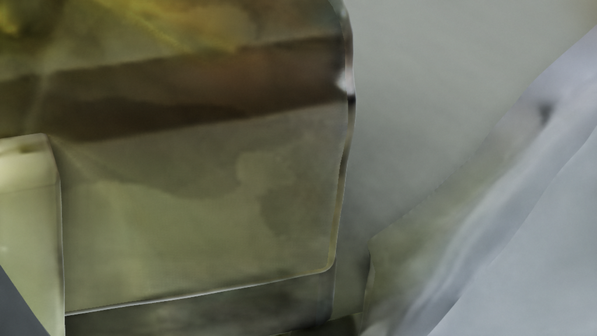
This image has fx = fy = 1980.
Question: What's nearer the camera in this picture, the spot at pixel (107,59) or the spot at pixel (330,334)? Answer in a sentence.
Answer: For the spot at pixel (107,59) versus the spot at pixel (330,334), closer to the camera is the spot at pixel (107,59).

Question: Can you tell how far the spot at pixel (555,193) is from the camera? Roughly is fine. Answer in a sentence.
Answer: From the lens, the spot at pixel (555,193) is about 25 inches away.

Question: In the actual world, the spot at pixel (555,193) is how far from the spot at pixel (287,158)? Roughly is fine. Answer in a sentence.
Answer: The spot at pixel (555,193) and the spot at pixel (287,158) are 4 inches apart.

